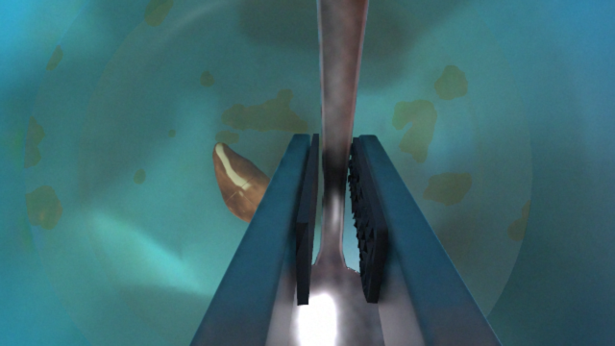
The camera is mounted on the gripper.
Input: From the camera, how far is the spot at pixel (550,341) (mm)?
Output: 113 mm
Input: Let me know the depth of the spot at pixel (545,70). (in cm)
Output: 12.5 cm
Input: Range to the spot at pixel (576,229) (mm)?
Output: 117 mm
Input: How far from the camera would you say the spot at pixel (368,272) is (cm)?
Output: 5.1 cm
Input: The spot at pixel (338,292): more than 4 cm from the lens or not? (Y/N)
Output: Y
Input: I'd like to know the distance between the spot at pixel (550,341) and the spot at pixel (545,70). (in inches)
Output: 4.7 in
